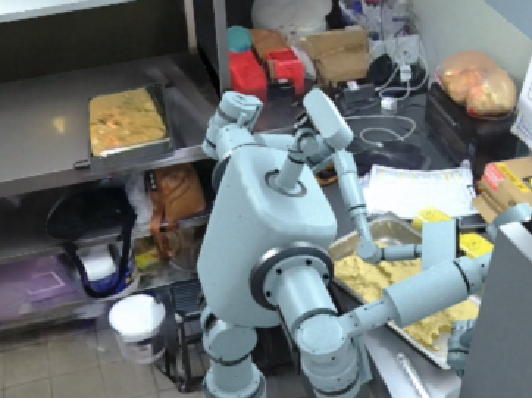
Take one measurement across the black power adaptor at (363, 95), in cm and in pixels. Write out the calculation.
Real span ≈ 12.8 cm
Endpoints: (344, 100), (376, 93)
Apparent span = √((376 - 344)² + (100 - 93)²) = 33 px
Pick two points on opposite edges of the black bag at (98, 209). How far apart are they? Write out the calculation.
Real span ≈ 32.2 cm
Endpoints: (47, 219), (130, 203)
Apparent span = √((130 - 47)² + (219 - 203)²) = 85 px
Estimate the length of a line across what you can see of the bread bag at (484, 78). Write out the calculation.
Real span ≈ 17.1 cm
Endpoints: (459, 104), (498, 65)
Apparent span = √((498 - 459)² + (104 - 65)²) = 55 px
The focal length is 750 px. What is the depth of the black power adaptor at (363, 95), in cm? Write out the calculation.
Depth = focal length · real span / apparent span = 750 · 12.8 / 33 = 290.9 cm
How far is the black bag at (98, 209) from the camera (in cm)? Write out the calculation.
Depth = focal length · real span / apparent span = 750 · 32.2 / 85 = 284.1 cm
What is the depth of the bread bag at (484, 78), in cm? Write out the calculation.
Depth = focal length · real span / apparent span = 750 · 17.1 / 55 = 233.2 cm
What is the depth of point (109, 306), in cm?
336.1
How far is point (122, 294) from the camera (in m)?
3.115
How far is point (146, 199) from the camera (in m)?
2.910
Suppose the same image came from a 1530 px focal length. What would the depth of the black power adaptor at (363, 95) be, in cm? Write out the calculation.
Depth = focal length · real span / apparent span = 1530 · 12.8 / 33 = 593.5 cm
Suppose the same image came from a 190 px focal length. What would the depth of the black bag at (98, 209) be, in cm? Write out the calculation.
Depth = focal length · real span / apparent span = 190 · 32.2 / 85 = 72.0 cm
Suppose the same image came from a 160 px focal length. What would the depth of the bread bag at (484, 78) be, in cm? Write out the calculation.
Depth = focal length · real span / apparent span = 160 · 17.1 / 55 = 49.7 cm
